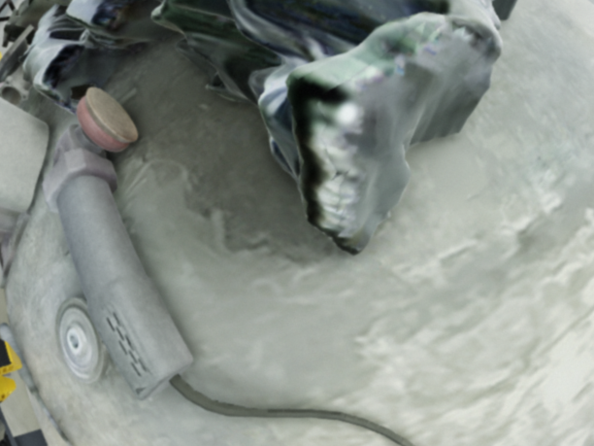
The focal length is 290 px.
Seen from the camera, the spot at <117, 262> lies at a depth of 190 millimetres.
Seen from the camera, the grey-green metal casting seen at <424, 60> lies at a depth of 104 millimetres.
Seen from the camera, the spot at <259, 102> lies at a depth of 143 millimetres.
Seen from the camera, the power tool cord seen at <193, 395> lies at a depth of 177 millimetres.
Seen from the camera, the spot at <246, 82> lies at a depth of 189 millimetres.
Seen from the camera, the grey angle grinder seen at <84, 163> lies at a depth of 201 millimetres.
Looking at the spot at <109, 332> and the spot at <489, 79>, the camera sits closer to the spot at <489, 79>.
A straight line from the grey-green metal casting seen at <424, 60> to the power tool cord seen at <193, 395> would be 251 millimetres long.
